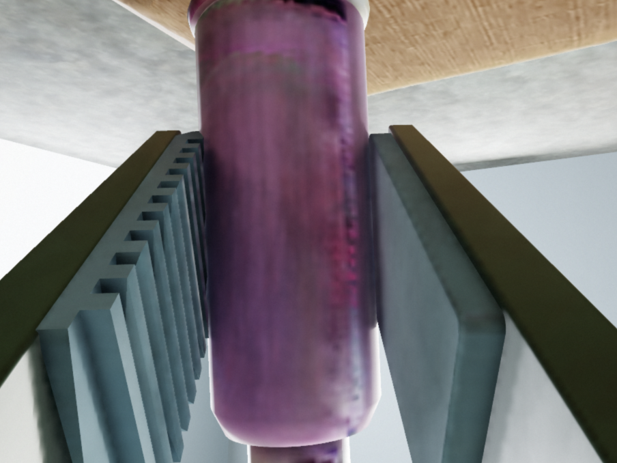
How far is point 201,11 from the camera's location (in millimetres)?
73

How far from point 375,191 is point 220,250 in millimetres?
22

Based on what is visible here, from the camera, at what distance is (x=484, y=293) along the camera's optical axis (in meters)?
0.04

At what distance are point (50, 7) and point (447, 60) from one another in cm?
165.2

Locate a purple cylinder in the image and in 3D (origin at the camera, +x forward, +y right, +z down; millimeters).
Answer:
[303,214], at (64, -1, -2)

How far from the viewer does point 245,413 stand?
0.06 meters

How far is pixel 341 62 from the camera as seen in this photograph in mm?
69

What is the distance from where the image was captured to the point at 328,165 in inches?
2.59

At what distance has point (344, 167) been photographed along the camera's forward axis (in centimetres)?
6.7

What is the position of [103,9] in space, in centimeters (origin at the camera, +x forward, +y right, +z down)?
(152.6, -59.5, -64.5)

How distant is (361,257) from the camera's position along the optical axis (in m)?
0.07

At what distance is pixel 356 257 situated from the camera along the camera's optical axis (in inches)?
2.64

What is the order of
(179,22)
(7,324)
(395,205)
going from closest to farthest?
(7,324) → (395,205) → (179,22)

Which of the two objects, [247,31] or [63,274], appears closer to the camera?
[63,274]

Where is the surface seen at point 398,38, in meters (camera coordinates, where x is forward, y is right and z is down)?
(0.187, 0.032, -0.069)

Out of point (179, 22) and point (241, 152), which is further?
point (179, 22)

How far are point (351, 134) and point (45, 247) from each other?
0.04 meters
